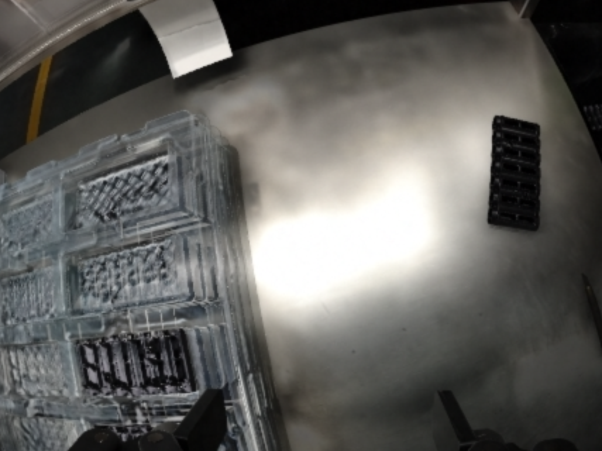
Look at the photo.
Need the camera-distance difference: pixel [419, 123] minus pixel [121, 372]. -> about 4.7 in
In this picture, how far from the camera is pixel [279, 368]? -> about 16.7 in
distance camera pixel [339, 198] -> about 17.8 in
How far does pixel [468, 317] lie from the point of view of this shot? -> about 15.6 in
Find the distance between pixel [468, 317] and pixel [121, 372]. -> about 15.5 in
